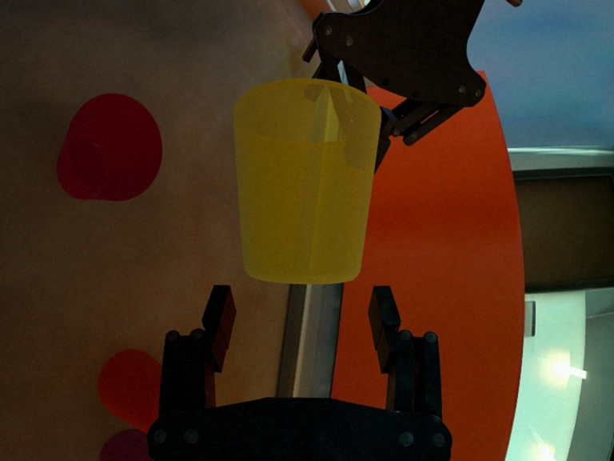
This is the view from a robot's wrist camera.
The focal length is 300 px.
Q: Distance from the spot at (x=253, y=413) to the crimson cup at (x=105, y=142)?
A: That's roughly 0.250 m.
Q: Distance from the spot at (x=409, y=422) to the yellow cup at (x=315, y=173)?
A: That's roughly 0.091 m.
Q: Distance from the spot at (x=420, y=84) to the spot at (x=344, y=30)?
A: That's roughly 0.043 m.
